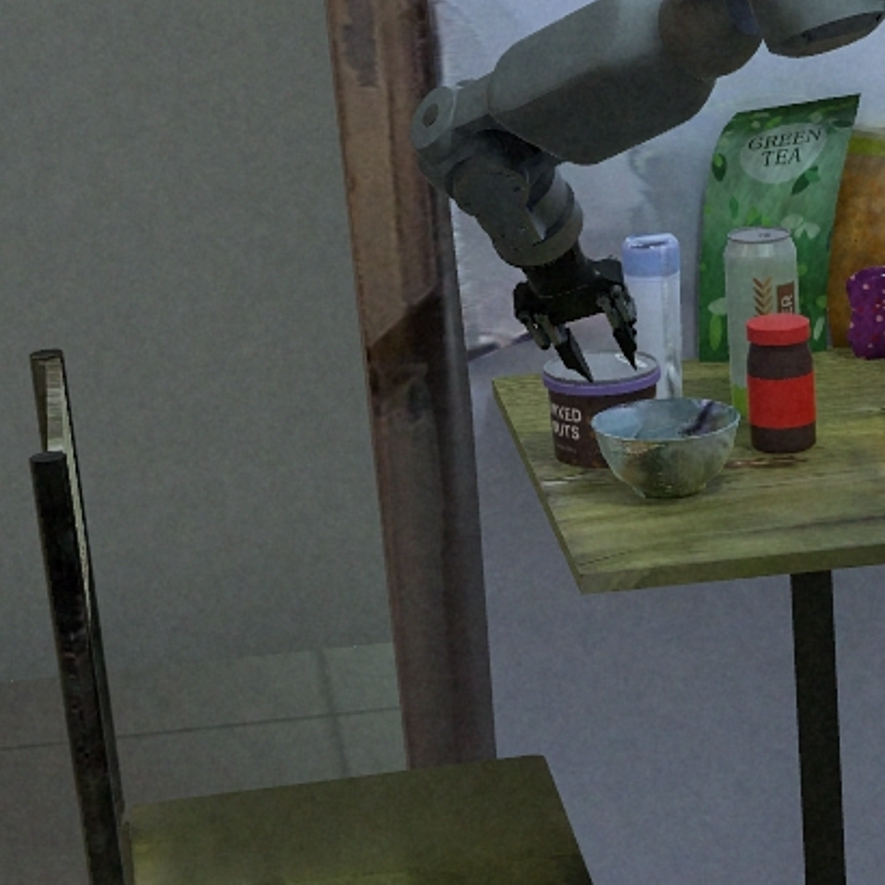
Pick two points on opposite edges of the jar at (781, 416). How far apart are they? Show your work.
Actual span ≈ 9.6 cm
Edges: (781, 345), (781, 455)
Span in pixels = 455 - 345 = 110 px
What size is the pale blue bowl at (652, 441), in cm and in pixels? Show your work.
Actual span ≈ 10.9 cm
Edges: (600, 447), (731, 447)
Span in pixels = 731 - 600 = 131 px
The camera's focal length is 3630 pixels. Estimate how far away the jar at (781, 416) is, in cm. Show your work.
Depth = focal length × actual span / span in pixels = 3630 × 9.6 / 110 = 316.8 cm
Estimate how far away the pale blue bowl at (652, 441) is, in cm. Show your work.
Depth = focal length × actual span / span in pixels = 3630 × 10.9 / 131 = 302.0 cm
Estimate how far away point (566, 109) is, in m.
2.64
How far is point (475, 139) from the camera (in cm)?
272.9
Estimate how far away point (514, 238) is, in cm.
277.4
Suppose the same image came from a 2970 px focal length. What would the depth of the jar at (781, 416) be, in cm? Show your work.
Depth = focal length × actual span / span in pixels = 2970 × 9.6 / 110 = 259.2 cm
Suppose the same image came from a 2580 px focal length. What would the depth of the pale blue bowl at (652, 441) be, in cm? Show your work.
Depth = focal length × actual span / span in pixels = 2580 × 10.9 / 131 = 214.7 cm
